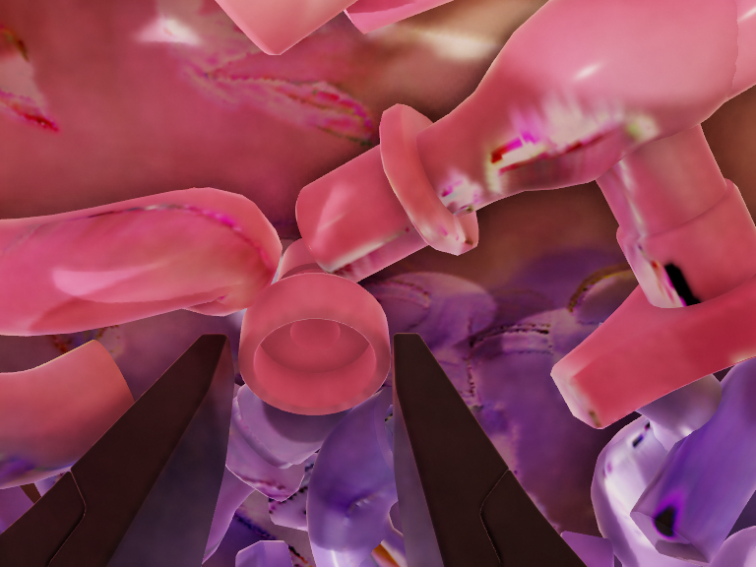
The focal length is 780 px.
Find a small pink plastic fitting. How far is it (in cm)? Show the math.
Position in the image: (325, 344)
Endpoints: (256, 299), (374, 393)
Size in pixels = sqrt((374 - 256)**2 + (393 - 299)**2) = 151 px
True size ~ 2.5 cm
Distance from the camera = focal length * true size / size in pixels = 780 * 2.5 / 151 = 12.9 cm
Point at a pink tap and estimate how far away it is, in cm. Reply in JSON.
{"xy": [646, 95], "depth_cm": 10.2}
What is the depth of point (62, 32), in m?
0.12
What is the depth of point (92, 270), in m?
0.11
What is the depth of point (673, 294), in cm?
11.5
